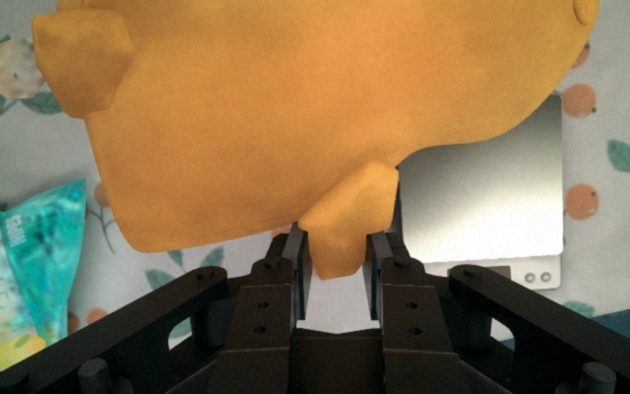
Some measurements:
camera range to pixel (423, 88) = 5.5 inches
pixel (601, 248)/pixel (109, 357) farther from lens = pixel (601, 248)
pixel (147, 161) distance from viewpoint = 5.6 inches
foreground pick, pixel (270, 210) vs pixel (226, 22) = pixel (226, 22)
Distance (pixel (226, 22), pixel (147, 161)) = 2.2 inches
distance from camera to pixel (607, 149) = 10.1 inches
